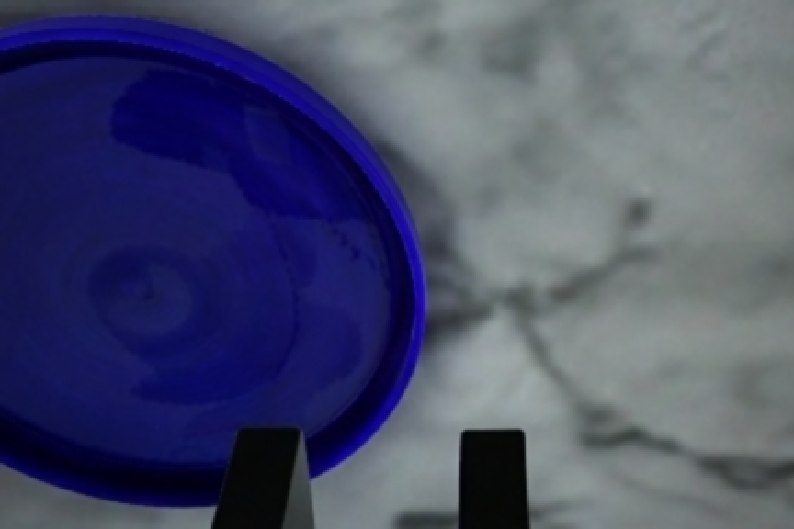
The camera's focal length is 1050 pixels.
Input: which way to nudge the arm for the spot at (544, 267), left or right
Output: right
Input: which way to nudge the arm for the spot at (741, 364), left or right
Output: right
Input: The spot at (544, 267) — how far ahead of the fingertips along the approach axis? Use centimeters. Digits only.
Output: 5.0
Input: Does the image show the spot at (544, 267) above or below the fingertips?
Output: above
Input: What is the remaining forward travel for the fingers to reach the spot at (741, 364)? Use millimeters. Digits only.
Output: 51
